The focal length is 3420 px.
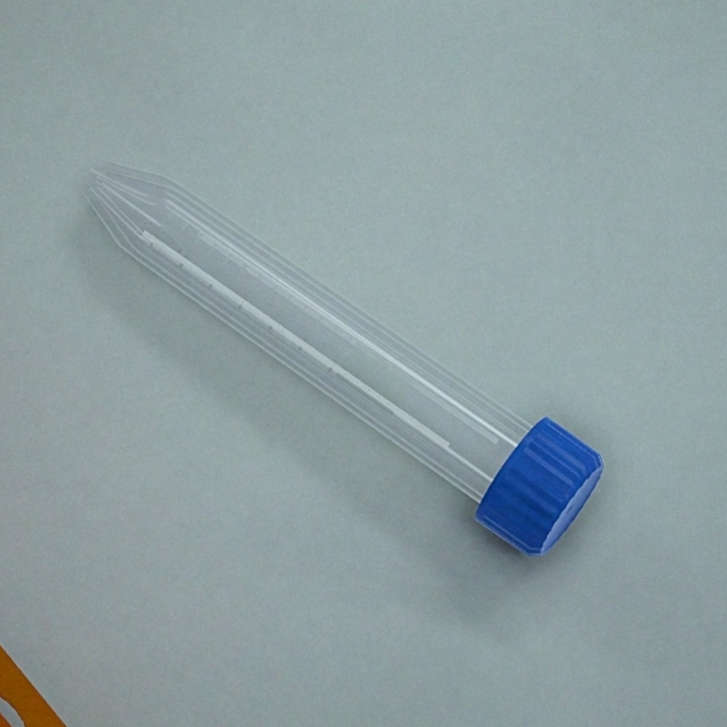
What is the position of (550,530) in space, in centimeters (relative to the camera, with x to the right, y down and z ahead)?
(3.1, 2.8, 57.0)

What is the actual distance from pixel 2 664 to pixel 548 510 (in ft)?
0.405

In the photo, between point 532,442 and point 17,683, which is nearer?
point 17,683

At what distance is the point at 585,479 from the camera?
570 mm

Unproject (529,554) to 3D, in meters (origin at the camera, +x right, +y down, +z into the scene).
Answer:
(0.028, 0.032, 0.577)

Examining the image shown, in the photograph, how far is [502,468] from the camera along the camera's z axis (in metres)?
0.570

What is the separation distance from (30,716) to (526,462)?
0.408 ft

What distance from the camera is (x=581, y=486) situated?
1.883 feet

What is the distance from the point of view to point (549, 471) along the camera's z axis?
0.569m

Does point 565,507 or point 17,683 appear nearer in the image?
point 17,683

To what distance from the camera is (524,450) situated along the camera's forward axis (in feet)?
1.872

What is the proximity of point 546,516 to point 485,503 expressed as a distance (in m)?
0.011

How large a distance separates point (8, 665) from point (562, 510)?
0.125 meters

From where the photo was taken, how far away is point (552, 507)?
0.568 metres

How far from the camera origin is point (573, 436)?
0.579 m

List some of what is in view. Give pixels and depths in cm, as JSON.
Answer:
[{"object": "blue capped tube", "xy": [217, 278], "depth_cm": 58.5}]

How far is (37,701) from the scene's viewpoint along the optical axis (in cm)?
47.6
